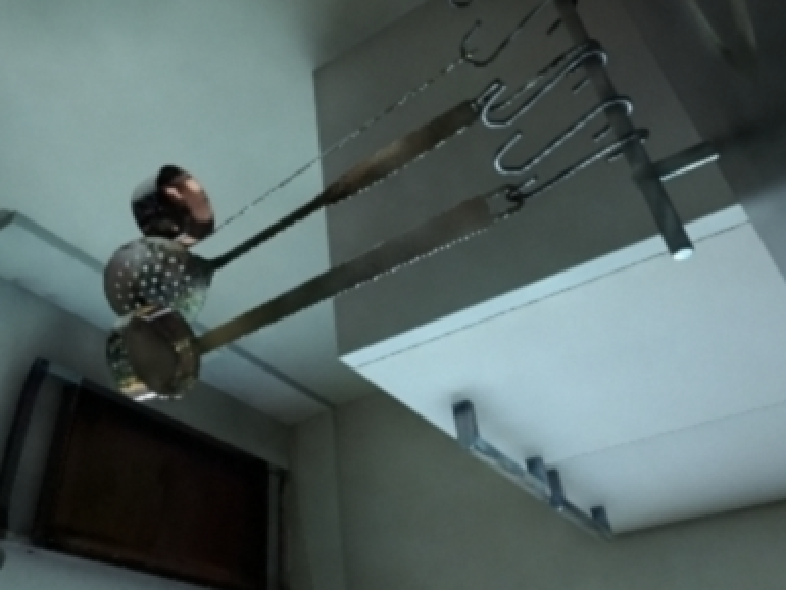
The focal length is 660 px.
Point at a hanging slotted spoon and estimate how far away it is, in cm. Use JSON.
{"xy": [446, 129], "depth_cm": 40.5}
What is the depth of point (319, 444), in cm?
120.4
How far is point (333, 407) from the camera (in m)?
1.241
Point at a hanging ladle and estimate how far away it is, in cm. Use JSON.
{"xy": [137, 352], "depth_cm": 45.3}
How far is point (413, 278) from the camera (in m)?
0.465
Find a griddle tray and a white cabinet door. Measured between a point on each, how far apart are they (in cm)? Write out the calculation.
Griddle tray: at (154, 490), depth ≈ 90.5 cm
White cabinet door: at (729, 454), depth ≈ 66.2 cm
Offset in the image plane ≈ 65.3 cm
Depth offset = 90.5 - 66.2 = 24.3 cm
Distance = sqrt(offset in the image plane^2 + depth offset^2) = sqrt(65.3^2 + 24.3^2) = 69.7 cm
